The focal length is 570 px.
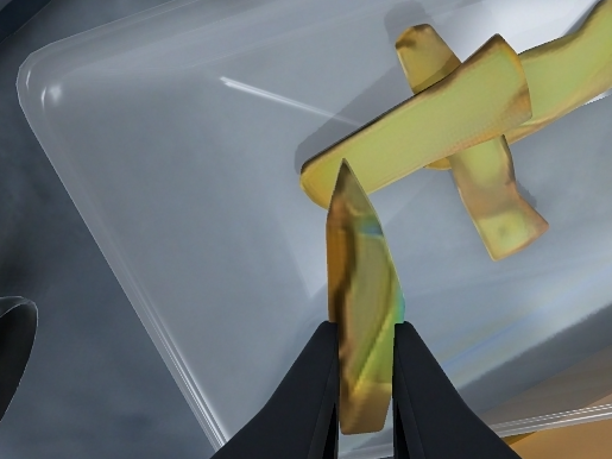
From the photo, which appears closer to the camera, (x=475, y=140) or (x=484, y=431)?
(x=484, y=431)

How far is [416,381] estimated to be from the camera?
0.081m

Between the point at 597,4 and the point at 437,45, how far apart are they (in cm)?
4.6

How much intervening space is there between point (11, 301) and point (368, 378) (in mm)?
105

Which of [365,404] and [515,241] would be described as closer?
[365,404]

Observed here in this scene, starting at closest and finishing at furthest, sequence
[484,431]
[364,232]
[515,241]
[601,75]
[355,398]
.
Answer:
[484,431] → [364,232] → [355,398] → [601,75] → [515,241]

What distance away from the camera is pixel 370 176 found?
186 mm

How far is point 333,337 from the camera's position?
0.098m

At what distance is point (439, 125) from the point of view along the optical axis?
6.76 inches

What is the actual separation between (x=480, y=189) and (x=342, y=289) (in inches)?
3.83

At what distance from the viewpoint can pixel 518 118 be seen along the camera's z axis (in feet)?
0.538

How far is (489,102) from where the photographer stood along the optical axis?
0.540ft

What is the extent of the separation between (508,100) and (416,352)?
0.101m

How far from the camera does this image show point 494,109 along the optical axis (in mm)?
165

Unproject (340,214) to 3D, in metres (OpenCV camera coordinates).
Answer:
(0.006, -0.002, 0.092)

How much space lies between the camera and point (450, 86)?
166 mm

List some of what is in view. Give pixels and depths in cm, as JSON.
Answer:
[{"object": "yellow food slice", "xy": [434, 121], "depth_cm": 17.2}]

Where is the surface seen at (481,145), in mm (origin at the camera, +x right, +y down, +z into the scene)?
(55, -26, 175)
